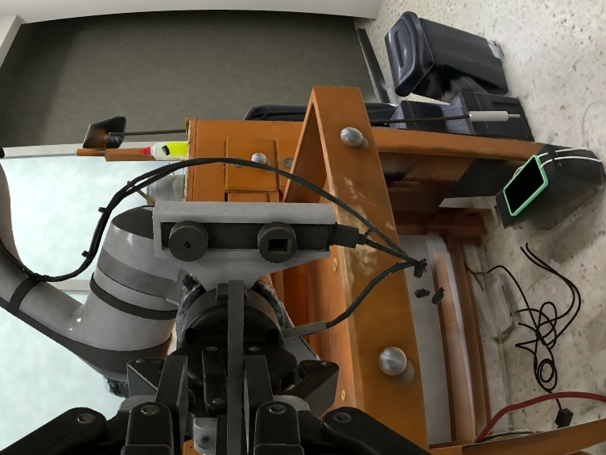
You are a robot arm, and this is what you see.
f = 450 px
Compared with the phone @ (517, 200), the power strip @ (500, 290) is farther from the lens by 278 mm.
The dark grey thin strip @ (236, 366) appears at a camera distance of 160 mm.
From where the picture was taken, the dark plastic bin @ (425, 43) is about 1096 mm away.
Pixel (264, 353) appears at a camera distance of 276 mm.
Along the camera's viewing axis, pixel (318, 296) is 867 mm out.
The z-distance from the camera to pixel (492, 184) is 1295 mm.
